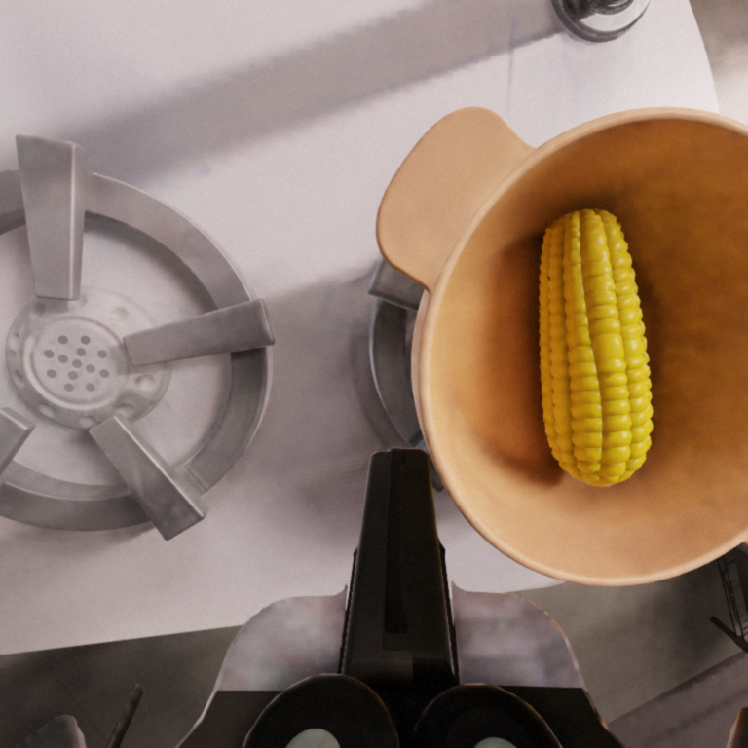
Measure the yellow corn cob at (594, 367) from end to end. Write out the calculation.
Real span ≈ 8.4 cm
Edges: (586, 209), (601, 486)
Span in the image = sqrt((601 - 586)^2 + (486 - 209)^2) = 277 px
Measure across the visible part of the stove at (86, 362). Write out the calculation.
Real span ≈ 13.5 cm
Edges: (85, 530), (88, 151)
Span in the image = sqrt((88 - 85)^2 + (530 - 151)^2) = 379 px
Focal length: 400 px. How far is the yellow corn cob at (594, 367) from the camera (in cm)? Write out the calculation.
Distance from the camera = focal length * real span / span in the image = 400 * 8.4 / 277 = 12.1 cm
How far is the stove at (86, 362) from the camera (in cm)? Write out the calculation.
Distance from the camera = focal length * real span / span in the image = 400 * 13.5 / 379 = 14.2 cm
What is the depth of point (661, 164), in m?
0.108
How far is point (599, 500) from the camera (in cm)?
13.8
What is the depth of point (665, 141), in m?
0.098
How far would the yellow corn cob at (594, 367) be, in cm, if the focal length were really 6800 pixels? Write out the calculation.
Distance from the camera = focal length * real span / span in the image = 6800 * 8.4 / 277 = 206.2 cm
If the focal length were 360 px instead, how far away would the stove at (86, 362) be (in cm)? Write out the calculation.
Distance from the camera = focal length * real span / span in the image = 360 * 13.5 / 379 = 12.8 cm
